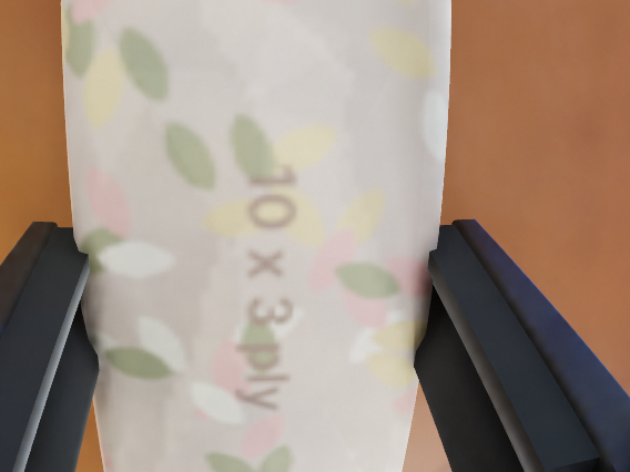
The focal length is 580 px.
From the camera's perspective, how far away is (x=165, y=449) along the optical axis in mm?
100

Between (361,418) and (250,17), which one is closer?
(250,17)

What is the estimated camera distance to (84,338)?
0.091 metres

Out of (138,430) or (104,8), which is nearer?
(104,8)

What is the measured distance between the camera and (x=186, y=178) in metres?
0.083

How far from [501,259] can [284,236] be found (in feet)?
0.116

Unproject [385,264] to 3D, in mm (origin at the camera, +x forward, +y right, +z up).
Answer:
(93, 11, -5)

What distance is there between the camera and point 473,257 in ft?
0.308

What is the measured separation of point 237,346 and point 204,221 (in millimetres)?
22

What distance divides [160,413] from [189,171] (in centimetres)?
4.4

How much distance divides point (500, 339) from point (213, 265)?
4.4cm

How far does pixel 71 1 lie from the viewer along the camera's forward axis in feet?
0.240

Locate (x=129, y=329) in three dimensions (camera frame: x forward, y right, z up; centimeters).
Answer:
(9.0, -3.0, -1.6)

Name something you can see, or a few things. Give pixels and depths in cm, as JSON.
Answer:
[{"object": "small package", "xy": [263, 274], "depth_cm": 9.0}]

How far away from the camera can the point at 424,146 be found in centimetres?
8.7

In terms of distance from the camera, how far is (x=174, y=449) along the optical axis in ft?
0.329

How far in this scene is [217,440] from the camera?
101mm

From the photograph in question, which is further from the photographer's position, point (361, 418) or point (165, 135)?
point (361, 418)
